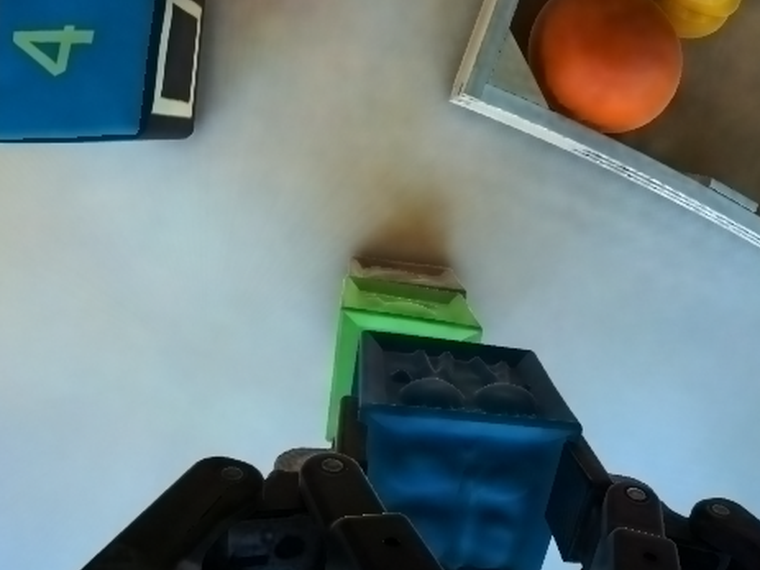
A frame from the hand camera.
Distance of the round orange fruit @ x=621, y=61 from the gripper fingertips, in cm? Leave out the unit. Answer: 17.5
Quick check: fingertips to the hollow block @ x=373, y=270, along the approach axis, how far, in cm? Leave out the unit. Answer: 16.1
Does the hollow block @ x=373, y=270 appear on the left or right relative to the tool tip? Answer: left
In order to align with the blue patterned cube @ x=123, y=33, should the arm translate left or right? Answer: left
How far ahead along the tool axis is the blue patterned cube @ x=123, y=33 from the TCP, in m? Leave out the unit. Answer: 0.100
